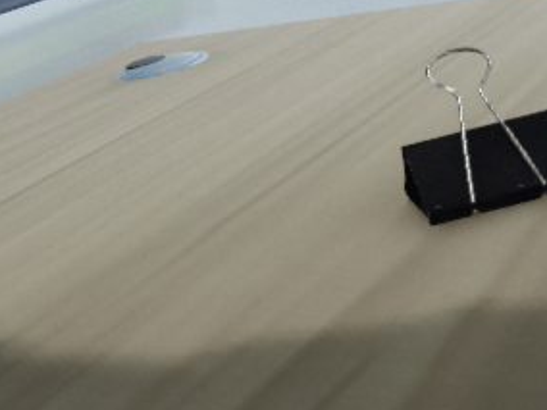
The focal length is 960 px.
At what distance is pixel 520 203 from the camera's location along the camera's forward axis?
0.289 metres

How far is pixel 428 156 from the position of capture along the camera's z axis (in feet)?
0.982

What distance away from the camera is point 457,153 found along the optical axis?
0.981ft

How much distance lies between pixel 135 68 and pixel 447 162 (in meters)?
0.408

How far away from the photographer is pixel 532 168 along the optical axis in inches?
11.45

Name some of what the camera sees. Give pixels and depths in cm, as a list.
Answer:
- black binder clip [509,179]: 29.2 cm
- grey disc [156,68]: 65.1 cm

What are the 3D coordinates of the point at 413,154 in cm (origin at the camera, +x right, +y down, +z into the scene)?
(4.4, -1.6, 30.0)

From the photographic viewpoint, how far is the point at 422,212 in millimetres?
296

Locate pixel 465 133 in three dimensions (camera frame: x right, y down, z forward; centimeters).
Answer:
(5.9, -2.2, 29.7)

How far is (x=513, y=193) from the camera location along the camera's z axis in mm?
288

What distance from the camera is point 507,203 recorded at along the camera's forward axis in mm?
288

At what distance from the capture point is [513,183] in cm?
29.1
